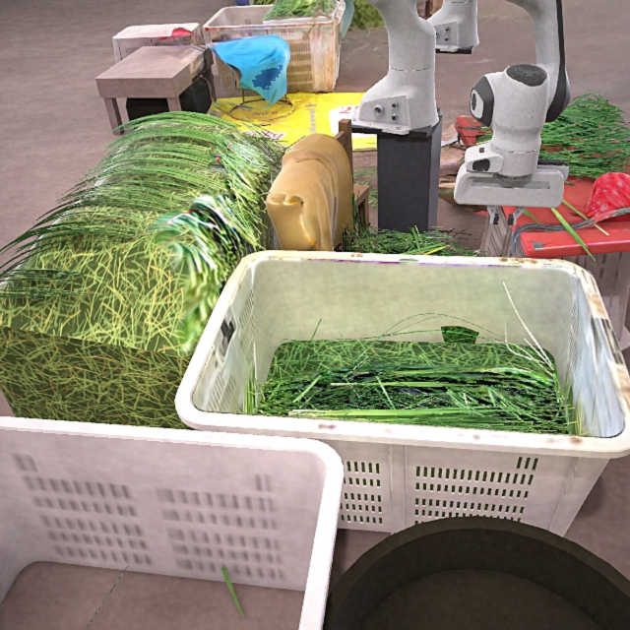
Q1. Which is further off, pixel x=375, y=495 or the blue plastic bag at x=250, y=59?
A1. blue plastic bag at x=250, y=59

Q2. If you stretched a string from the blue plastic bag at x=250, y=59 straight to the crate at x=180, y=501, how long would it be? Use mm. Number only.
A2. 2202

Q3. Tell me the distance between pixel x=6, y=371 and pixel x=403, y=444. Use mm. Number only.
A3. 861

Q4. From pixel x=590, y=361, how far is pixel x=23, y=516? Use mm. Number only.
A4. 1008

